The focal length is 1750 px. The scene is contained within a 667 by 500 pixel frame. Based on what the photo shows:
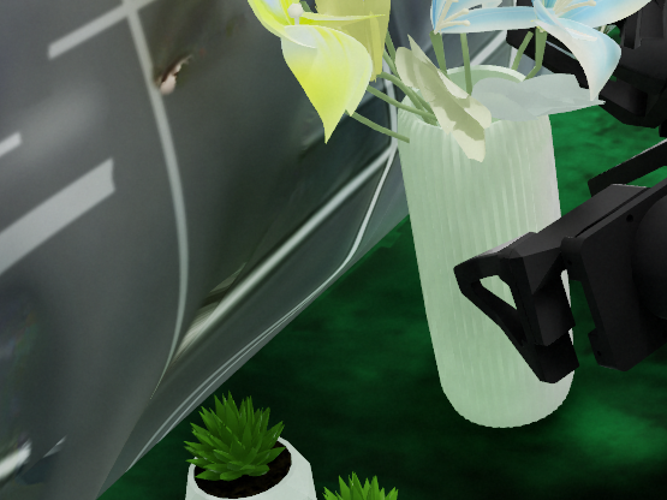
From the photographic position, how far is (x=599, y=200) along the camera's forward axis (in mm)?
772

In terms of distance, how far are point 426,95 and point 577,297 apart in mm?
287

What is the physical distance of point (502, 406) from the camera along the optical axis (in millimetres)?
890

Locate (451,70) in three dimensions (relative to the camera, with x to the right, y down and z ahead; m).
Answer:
(0.058, -0.088, 0.858)

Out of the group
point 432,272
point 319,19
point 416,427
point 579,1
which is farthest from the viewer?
point 416,427

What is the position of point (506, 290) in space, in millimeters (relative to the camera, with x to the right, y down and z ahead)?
(84, 20, 849)

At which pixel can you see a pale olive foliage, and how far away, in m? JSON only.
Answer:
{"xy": [452, 117], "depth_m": 0.747}

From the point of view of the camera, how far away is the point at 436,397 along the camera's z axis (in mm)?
937

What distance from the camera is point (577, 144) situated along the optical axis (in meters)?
1.133

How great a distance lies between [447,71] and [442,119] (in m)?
0.129

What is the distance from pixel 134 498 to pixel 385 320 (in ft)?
0.611

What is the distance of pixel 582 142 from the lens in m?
1.134

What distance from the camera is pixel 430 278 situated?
0.865 meters

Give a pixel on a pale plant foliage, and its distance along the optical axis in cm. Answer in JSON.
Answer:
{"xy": [545, 87], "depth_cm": 78.4}

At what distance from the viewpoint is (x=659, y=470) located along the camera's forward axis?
2.822 ft

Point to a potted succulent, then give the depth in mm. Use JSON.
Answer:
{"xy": [264, 480], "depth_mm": 833}

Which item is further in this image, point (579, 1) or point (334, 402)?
point (334, 402)

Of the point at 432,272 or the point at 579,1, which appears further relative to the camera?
the point at 432,272

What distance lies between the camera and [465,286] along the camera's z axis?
2.701 ft

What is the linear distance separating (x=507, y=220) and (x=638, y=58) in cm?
9.9
